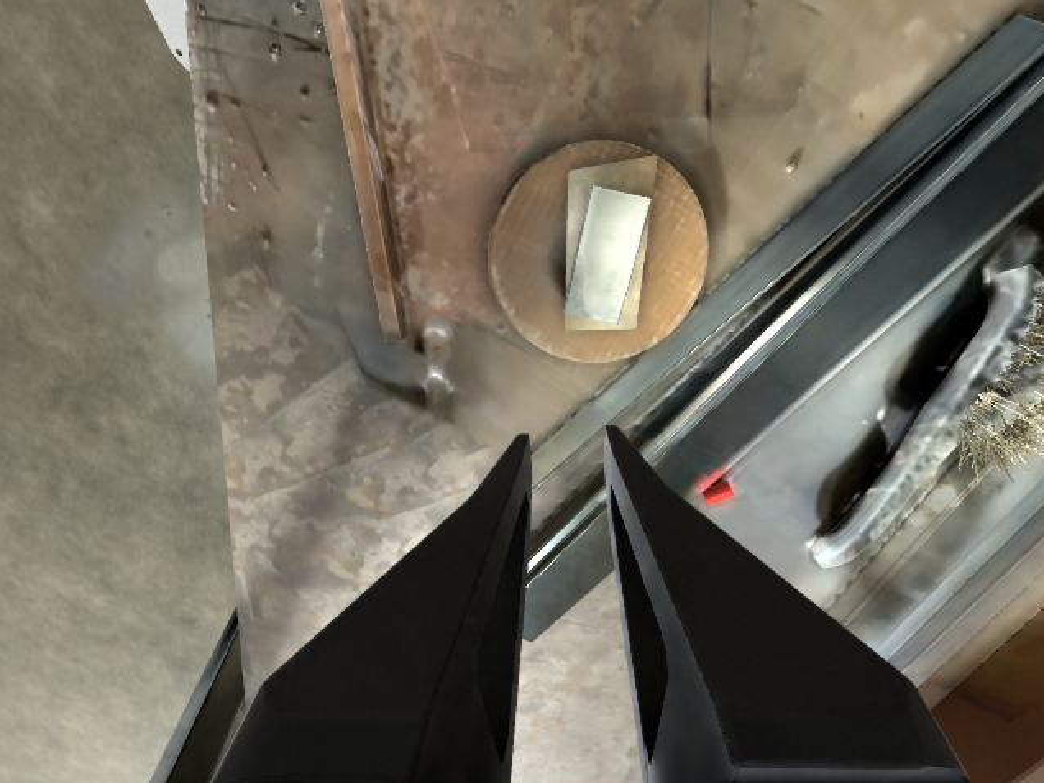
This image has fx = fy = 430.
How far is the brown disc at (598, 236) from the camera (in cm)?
27.6
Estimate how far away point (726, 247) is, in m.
0.28
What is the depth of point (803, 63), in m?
0.25
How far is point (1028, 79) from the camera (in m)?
0.23
